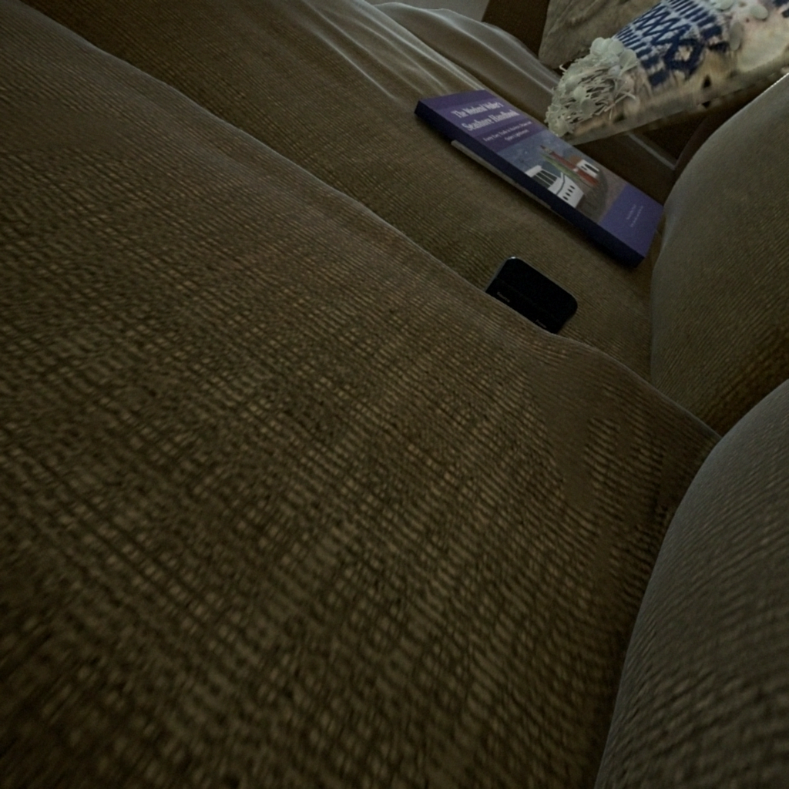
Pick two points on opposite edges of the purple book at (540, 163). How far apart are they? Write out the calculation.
Physical size ≈ 22.9 cm
Endpoints: (439, 96), (652, 239)
Size in the image = √((652 - 439)² + (239 - 96)²) = 257 px
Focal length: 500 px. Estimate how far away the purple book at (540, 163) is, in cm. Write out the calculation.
Depth = focal length · physical size / size in the image = 500 · 22.9 / 257 = 44.6 cm
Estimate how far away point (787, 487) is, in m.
0.120
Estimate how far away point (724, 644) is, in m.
0.102
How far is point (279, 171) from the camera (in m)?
0.258
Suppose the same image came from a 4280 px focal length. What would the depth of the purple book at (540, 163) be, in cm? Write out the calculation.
Depth = focal length · physical size / size in the image = 4280 · 22.9 / 257 = 381.4 cm
